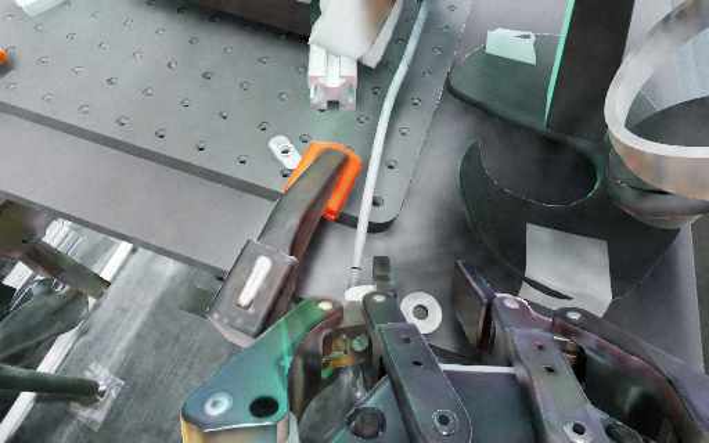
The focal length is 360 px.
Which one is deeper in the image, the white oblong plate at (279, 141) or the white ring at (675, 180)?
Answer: white oblong plate
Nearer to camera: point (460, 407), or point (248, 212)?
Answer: point (460, 407)
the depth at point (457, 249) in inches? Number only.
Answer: 7.4
